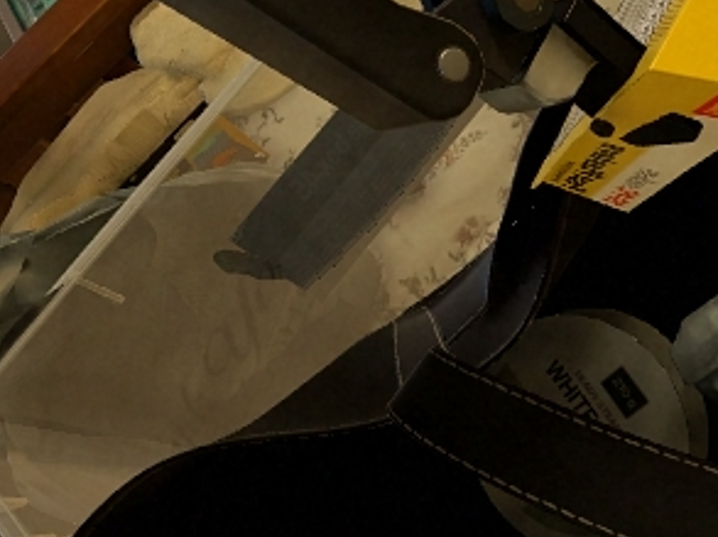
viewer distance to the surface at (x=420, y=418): 0.226 metres
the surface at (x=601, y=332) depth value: 0.396 metres
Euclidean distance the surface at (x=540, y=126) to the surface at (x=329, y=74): 0.284 metres
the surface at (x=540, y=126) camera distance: 0.371 metres
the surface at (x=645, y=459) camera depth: 0.183 metres
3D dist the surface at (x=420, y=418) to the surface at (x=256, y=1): 0.157 metres
